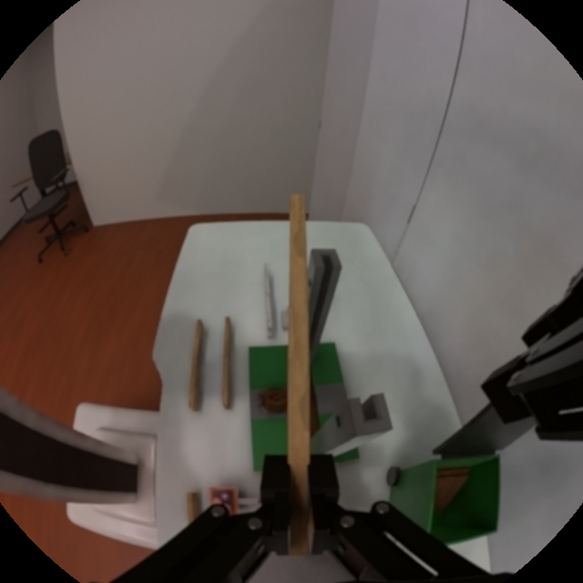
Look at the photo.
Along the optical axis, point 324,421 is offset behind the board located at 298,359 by 8.8 inches.
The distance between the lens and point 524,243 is 8.0 inches.
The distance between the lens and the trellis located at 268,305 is 16.0 inches.
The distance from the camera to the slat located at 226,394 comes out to 12.1 inches.
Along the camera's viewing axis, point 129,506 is 16.2 inches out.
